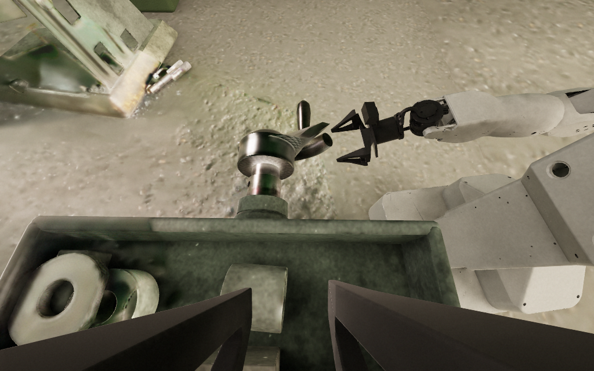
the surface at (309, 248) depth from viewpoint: 15 cm
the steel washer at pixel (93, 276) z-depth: 12 cm
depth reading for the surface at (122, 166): 127 cm
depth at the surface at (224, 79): 156 cm
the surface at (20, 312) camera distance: 11 cm
